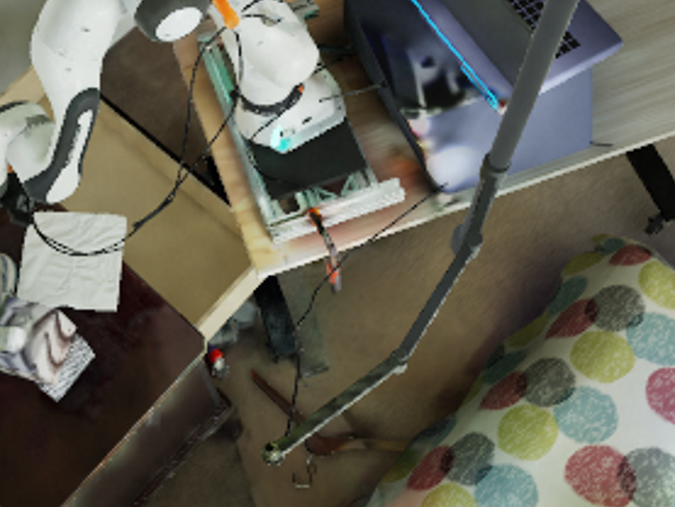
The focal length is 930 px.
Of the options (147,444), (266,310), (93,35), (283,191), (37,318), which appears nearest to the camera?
(93,35)

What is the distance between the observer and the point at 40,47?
50.92 inches

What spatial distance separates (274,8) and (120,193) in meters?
0.902

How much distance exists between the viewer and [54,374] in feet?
5.364

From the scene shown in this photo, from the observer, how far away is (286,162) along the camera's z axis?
1865mm

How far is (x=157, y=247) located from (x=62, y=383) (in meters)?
0.526

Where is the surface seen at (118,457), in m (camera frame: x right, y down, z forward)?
(-0.452, 0.419, 1.941)

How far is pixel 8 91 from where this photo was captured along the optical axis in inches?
84.95

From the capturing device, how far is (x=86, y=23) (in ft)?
4.084

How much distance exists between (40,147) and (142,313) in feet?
1.597

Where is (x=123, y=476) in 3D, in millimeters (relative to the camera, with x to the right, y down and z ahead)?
(-476, 493, 2092)

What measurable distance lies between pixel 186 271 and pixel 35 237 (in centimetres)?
40.5

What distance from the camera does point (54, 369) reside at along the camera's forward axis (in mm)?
1628

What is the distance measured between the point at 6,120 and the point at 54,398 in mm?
575

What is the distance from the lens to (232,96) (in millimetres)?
1910

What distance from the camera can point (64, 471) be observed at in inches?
68.19

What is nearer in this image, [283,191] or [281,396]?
[283,191]

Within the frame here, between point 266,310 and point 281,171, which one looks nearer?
point 281,171

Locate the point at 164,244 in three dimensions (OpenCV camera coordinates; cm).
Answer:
(-40.6, -1.7, 218.3)

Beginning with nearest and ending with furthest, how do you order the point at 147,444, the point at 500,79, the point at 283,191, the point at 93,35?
1. the point at 93,35
2. the point at 500,79
3. the point at 283,191
4. the point at 147,444

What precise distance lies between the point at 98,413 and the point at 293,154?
62.8 centimetres

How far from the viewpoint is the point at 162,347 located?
71.41 inches

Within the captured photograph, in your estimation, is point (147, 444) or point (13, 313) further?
point (147, 444)
